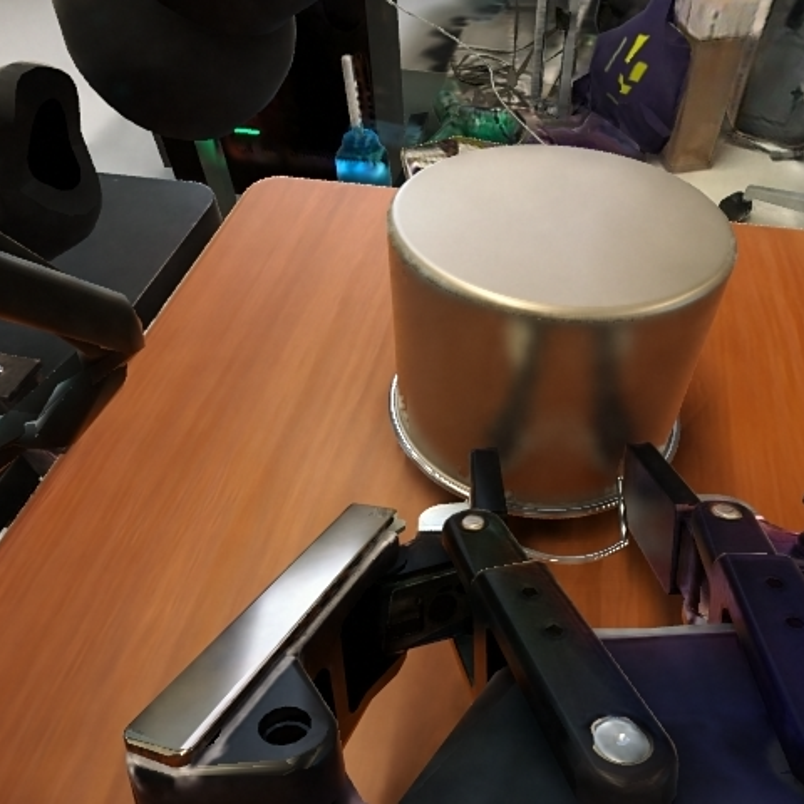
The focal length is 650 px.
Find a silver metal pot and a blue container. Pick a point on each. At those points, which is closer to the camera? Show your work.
Silver metal pot: pixel (526, 257), depth ≈ 15.1 cm
Blue container: pixel (360, 159), depth ≈ 142.6 cm
Depths: 15.1 < 142.6
Closer to the camera: silver metal pot
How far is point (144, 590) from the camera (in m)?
0.18
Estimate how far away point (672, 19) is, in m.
1.66
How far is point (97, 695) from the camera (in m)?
0.16
